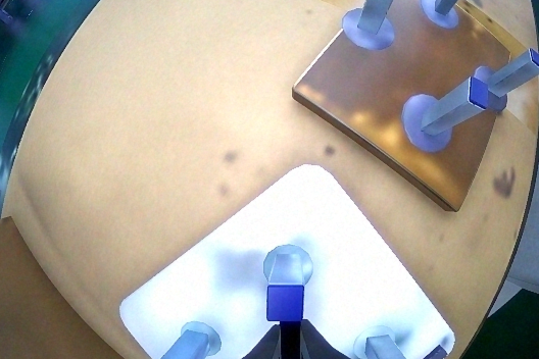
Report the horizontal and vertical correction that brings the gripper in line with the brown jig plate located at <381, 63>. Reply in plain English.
Move the gripper 0.050m right and 0.126m up.
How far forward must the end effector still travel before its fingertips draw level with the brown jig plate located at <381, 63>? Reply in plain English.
Something like 0.040m.
